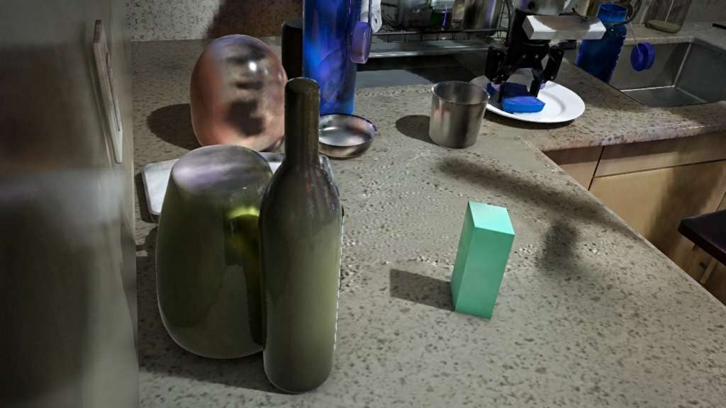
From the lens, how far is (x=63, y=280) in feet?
0.862

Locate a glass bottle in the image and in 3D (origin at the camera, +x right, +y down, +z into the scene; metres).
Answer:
[308,319], at (-0.043, 0.092, 0.447)

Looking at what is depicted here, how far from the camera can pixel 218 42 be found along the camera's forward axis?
2.595 ft

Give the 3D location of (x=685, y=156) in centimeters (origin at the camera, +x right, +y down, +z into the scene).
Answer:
(65.8, -9.8, 113.7)

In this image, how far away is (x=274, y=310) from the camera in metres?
0.447

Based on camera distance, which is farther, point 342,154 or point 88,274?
point 342,154

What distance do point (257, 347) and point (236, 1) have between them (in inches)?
37.09

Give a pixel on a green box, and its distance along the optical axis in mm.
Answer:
(476, 256), 555 mm

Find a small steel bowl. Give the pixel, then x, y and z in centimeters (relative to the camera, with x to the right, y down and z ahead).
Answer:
(357, 138), at (-0.9, -10.7, 91.2)

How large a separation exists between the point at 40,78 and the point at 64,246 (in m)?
0.084

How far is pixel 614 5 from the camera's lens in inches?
51.75

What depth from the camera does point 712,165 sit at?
1.185m

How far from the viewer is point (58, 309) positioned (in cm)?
24.5

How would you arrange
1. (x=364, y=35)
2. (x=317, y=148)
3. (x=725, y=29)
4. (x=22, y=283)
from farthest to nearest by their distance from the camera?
(x=725, y=29) > (x=364, y=35) > (x=317, y=148) > (x=22, y=283)

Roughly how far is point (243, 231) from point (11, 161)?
0.262 meters

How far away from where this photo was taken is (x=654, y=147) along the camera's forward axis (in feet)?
3.578

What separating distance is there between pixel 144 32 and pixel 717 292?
1588mm

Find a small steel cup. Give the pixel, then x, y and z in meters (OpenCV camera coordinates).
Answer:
(459, 131), at (0.153, -0.116, 0.887)

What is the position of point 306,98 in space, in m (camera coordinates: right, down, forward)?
(-0.036, -0.069, 0.361)

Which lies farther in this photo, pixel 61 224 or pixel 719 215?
pixel 719 215

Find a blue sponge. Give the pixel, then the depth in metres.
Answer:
(519, 103), 1.019 metres

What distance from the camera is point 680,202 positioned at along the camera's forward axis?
1220 millimetres
